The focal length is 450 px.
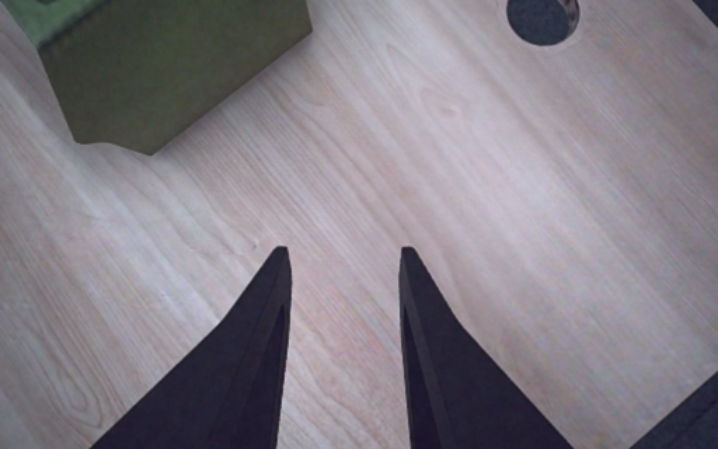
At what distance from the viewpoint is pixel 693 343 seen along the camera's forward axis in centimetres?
28.7

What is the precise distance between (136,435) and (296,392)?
23.3 centimetres

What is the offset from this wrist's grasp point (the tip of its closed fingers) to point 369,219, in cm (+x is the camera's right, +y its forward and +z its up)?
(1.1, 17.2, 1.3)

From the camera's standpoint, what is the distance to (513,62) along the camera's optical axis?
0.307m

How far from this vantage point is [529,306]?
0.951ft

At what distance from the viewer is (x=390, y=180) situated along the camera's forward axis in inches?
11.75

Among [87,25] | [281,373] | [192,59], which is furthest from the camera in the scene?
[192,59]

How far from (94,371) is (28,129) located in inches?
6.53

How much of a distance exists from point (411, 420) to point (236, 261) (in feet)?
0.684

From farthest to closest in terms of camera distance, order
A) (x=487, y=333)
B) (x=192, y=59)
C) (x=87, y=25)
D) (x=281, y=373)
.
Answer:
(x=487, y=333) → (x=192, y=59) → (x=87, y=25) → (x=281, y=373)

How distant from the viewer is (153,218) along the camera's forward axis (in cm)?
29.6

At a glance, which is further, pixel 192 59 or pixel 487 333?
pixel 487 333

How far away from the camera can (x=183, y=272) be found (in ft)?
0.959

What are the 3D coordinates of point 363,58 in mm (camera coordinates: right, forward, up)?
(3, 307, 113)

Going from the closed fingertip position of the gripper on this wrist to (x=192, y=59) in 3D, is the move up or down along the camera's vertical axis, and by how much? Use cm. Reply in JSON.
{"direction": "up", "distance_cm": 9.9}

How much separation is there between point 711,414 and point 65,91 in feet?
3.737

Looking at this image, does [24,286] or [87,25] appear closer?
[87,25]

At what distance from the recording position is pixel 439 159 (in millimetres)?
300

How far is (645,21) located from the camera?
310 mm

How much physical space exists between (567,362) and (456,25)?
23.4 centimetres

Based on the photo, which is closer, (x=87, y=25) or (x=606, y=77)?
(x=87, y=25)

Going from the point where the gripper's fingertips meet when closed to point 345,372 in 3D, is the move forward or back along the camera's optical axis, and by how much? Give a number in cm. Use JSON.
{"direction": "forward", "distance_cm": 16.2}

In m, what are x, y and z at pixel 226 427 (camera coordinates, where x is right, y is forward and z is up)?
(-0.021, 0.071, -0.032)

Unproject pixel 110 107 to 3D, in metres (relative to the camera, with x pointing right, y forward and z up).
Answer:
(-0.127, 0.230, 0.060)

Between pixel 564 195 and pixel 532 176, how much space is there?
24 mm

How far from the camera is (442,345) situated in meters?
0.082

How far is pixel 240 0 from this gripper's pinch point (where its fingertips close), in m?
0.173
